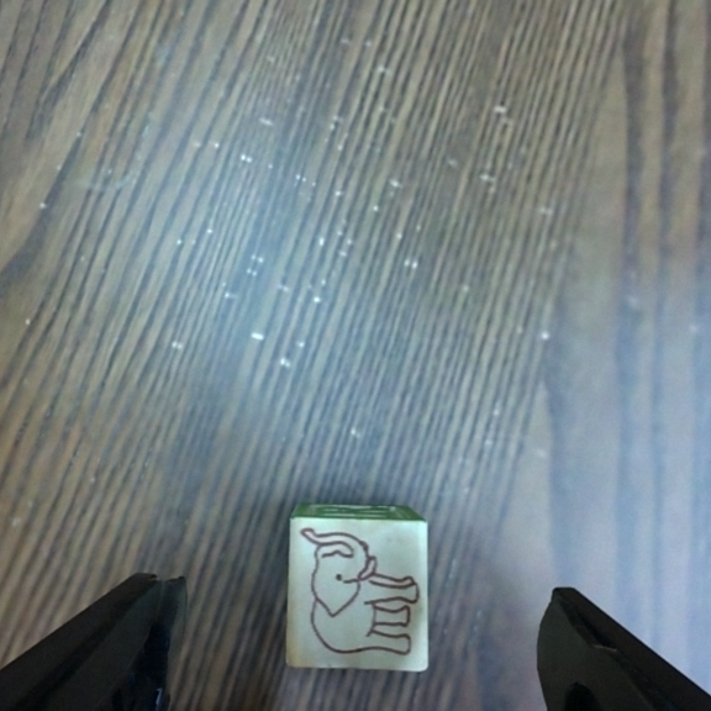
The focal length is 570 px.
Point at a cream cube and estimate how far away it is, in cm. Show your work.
Pixel: (340, 610)
Edges: (356, 668), (361, 505)
Size in pixels = √((361 - 356)² + (668 - 505)²) = 163 px
Actual size ≈ 3.5 cm
Depth = focal length · actual size / size in pixels = 570 · 3.5 / 163 = 12.2 cm
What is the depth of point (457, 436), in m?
0.15
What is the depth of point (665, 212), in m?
0.16
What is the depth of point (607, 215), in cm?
16.3
